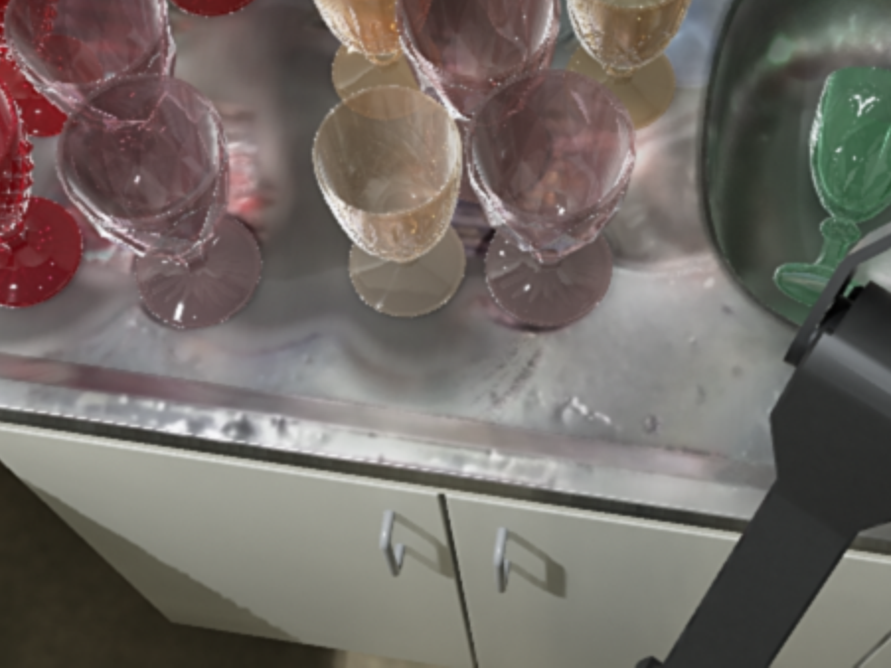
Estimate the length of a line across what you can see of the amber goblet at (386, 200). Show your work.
True size ≈ 6.9 cm
Edges: (328, 203), (456, 198)
Apparent size = √((456 - 328)² + (203 - 198)²) = 128 px
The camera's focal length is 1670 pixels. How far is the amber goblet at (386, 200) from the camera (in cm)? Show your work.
Depth = focal length · true size / apparent size = 1670 · 6.9 / 128 = 90.0 cm
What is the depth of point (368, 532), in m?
1.241
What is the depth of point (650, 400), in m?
0.986
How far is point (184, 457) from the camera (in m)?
1.125
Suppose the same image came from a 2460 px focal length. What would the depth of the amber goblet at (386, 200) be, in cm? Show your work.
Depth = focal length · true size / apparent size = 2460 · 6.9 / 128 = 132.6 cm
